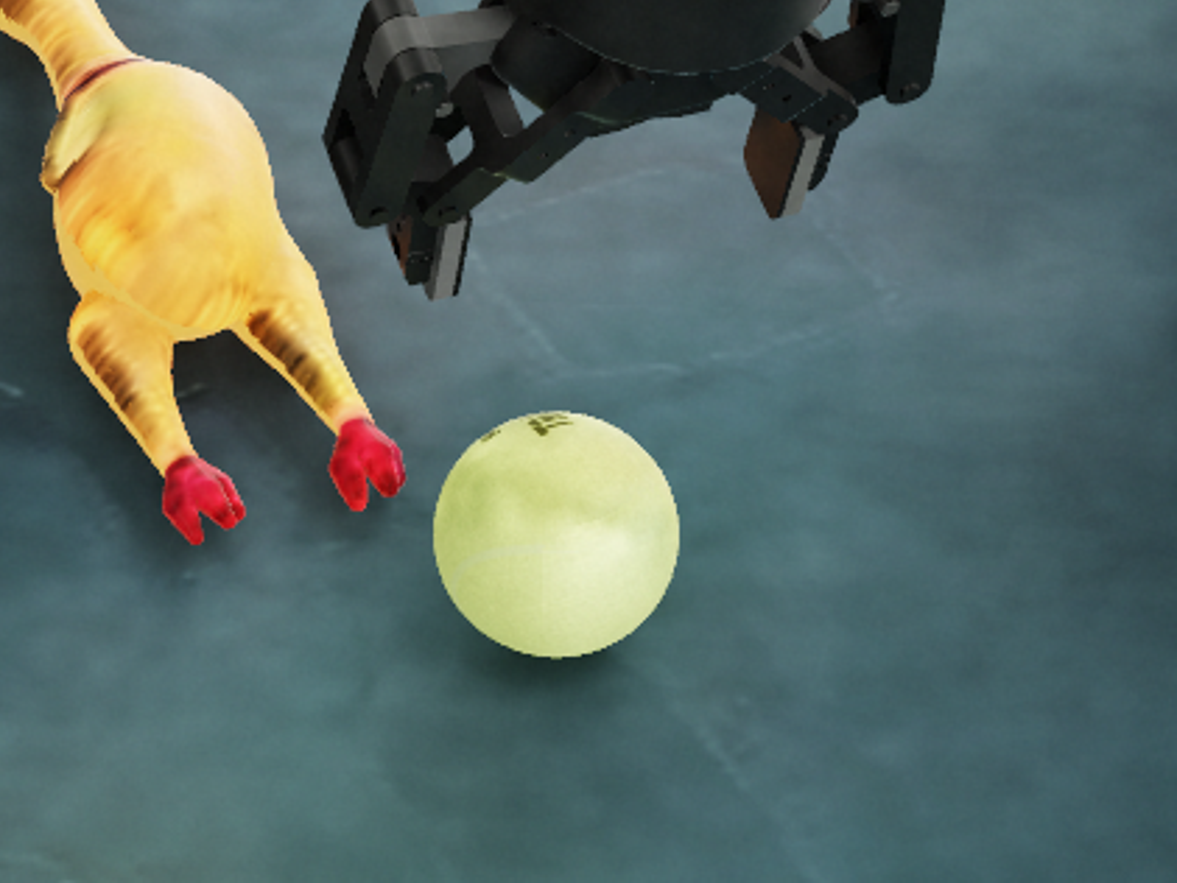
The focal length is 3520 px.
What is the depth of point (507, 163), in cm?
81.6
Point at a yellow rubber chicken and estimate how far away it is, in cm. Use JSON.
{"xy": [197, 194], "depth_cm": 104.9}
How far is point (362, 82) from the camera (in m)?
0.81
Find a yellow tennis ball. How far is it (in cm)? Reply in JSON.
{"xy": [585, 551], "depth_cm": 92.5}
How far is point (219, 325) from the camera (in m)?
1.06
